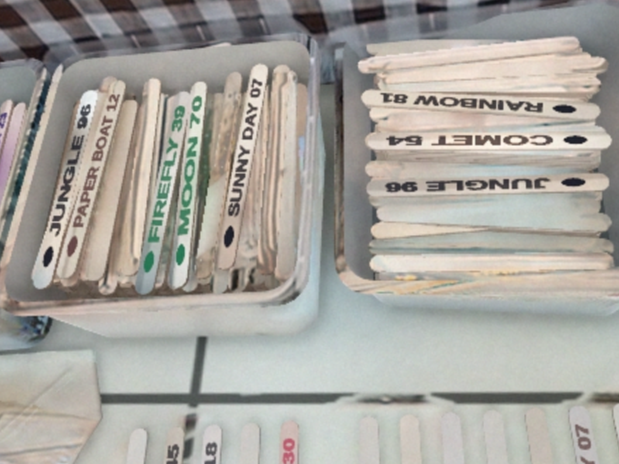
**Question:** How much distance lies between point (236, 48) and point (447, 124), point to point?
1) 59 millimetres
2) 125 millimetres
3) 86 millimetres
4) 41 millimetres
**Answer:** 2) 125 millimetres

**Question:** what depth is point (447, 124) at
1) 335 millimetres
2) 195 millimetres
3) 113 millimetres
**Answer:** 1) 335 millimetres

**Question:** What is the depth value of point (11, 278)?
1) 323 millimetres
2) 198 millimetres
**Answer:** 1) 323 millimetres

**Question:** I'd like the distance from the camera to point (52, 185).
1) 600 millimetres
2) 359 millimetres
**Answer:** 2) 359 millimetres

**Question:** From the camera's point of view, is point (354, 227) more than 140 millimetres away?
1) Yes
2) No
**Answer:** 1) Yes

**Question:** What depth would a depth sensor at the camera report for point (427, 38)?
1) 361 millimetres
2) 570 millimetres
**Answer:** 1) 361 millimetres

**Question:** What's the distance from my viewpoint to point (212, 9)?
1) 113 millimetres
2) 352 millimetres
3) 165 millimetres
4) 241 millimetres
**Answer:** 2) 352 millimetres

